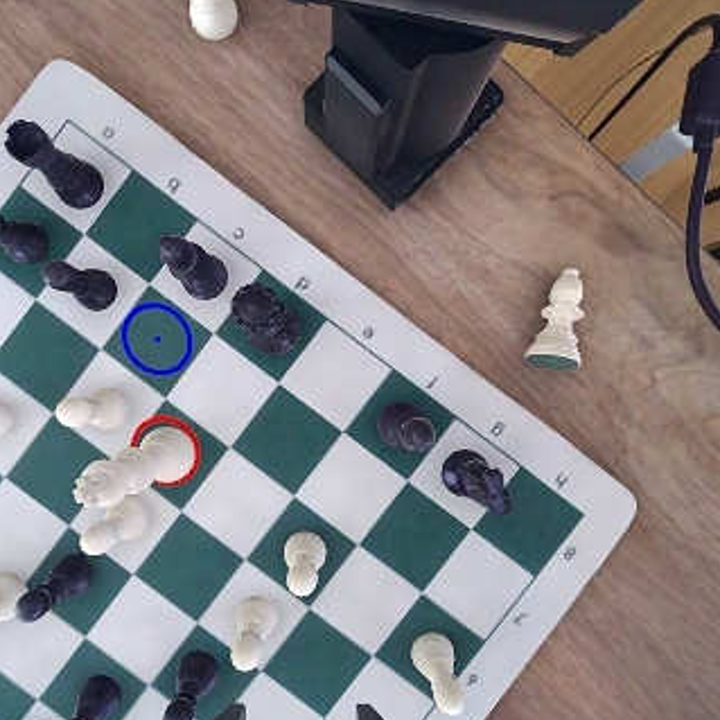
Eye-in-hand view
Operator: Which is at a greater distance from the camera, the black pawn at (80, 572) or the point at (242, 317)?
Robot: The black pawn at (80, 572)
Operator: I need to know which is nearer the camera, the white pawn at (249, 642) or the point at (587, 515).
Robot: The white pawn at (249, 642)
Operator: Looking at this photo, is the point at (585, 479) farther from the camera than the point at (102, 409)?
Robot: Yep
